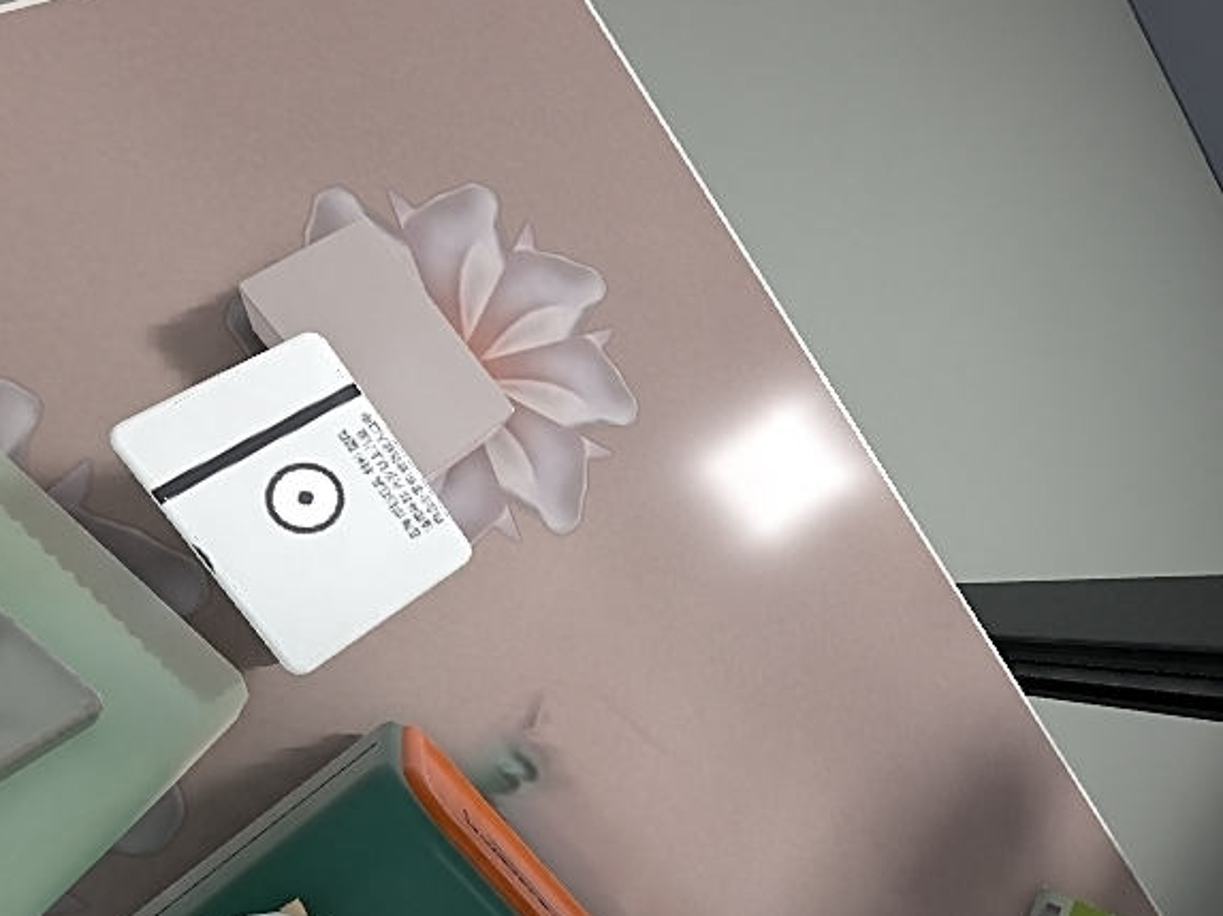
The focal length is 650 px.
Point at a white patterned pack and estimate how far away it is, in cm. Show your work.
Position in the image: (233, 440)
Edge pixels: (209, 379), (381, 623)
Span in the image = √((381 − 209)² + (623 − 379)²) = 299 px
Actual span ≈ 7.9 cm
Distance = focal length × actual span / span in the image = 650 × 7.9 / 299 = 17.2 cm
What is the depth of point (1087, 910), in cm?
40.5
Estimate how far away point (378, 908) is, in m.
0.166
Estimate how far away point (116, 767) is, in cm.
13.3
